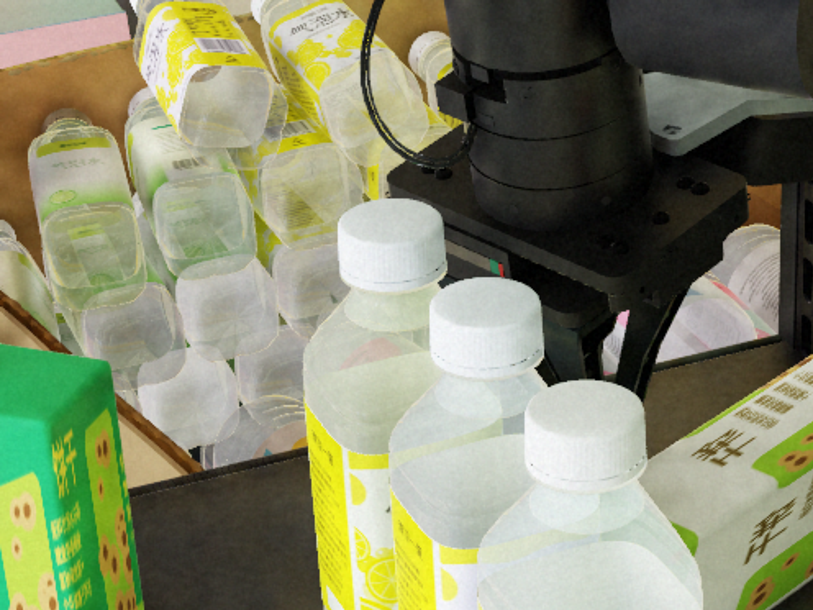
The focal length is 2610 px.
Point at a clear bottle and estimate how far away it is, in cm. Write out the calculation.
Position in the image: (218, 87)
Edge pixels: (162, 106), (255, 50)
Size in pixels = √((255 - 162)² + (106 - 50)²) = 109 px
Physical size ≈ 6.3 cm
Distance = focal length × physical size / size in pixels = 2610 × 6.3 / 109 = 150.9 cm
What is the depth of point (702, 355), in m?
1.04
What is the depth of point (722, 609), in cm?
86.3
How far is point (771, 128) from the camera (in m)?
0.85
